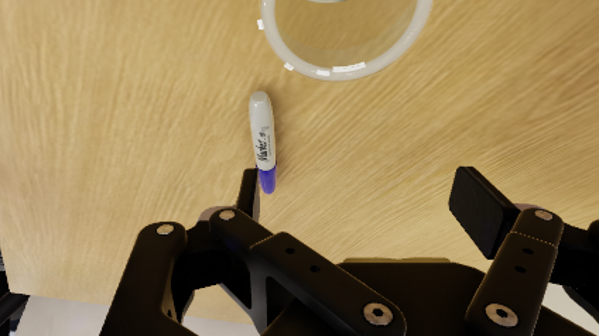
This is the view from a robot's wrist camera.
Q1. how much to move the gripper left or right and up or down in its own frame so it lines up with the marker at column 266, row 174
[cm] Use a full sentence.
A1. To line the gripper up with the marker at column 266, row 174 in its own frame, it should move 4.8 cm left and 8.2 cm down.

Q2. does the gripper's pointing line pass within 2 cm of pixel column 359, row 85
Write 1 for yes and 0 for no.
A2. 0

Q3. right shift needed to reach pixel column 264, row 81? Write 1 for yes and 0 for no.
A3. 0

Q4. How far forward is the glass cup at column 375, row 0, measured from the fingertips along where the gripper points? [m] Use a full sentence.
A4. The approach depth from the fingertips to the glass cup at column 375, row 0 is about 0.010 m.

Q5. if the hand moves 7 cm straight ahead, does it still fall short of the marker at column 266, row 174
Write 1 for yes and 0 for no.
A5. 1

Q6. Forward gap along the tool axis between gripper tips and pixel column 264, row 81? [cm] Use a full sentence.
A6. The gripper's remaining advance to be level with pixel column 264, row 81 is 13.9 cm.

